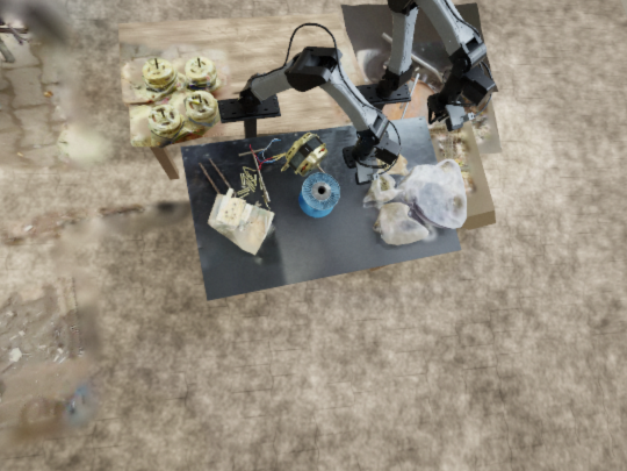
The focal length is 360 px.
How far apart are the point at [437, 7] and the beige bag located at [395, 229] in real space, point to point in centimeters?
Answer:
62.4cm
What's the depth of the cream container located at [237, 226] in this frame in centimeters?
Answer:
110.1cm
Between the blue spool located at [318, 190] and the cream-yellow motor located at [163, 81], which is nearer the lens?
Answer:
the blue spool
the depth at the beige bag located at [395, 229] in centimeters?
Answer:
120.5cm
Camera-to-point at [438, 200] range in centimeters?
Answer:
122.9cm
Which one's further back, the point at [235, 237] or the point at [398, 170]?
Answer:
the point at [398, 170]
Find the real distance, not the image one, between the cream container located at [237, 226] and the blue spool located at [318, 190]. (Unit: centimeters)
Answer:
28.5cm
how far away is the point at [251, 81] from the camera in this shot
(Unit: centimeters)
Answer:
111.1cm
